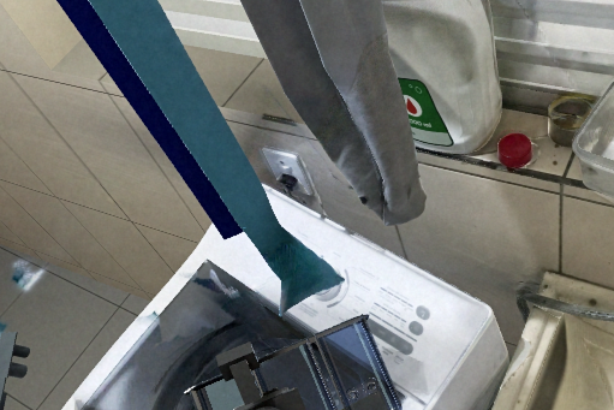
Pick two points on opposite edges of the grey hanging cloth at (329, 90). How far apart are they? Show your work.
Physical span ≈ 12.2 cm
Opposite edges: (294, 107), (392, 61)
Span in pixels = √((392 - 294)² + (107 - 61)²) = 108 px
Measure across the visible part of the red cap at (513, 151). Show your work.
Physical span ≈ 4.9 cm
Opposite edges: (497, 151), (532, 151)
Span in pixels = 532 - 497 = 35 px
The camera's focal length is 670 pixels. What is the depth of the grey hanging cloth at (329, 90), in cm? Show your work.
Depth = focal length × physical span / span in pixels = 670 × 12.2 / 108 = 75.7 cm
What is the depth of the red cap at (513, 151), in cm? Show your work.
Depth = focal length × physical span / span in pixels = 670 × 4.9 / 35 = 93.8 cm
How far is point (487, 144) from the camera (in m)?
1.014
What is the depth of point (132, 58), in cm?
52.8
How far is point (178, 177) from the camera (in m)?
1.504
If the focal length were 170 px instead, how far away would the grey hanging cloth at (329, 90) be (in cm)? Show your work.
Depth = focal length × physical span / span in pixels = 170 × 12.2 / 108 = 19.2 cm
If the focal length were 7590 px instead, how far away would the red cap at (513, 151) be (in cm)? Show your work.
Depth = focal length × physical span / span in pixels = 7590 × 4.9 / 35 = 1062.6 cm
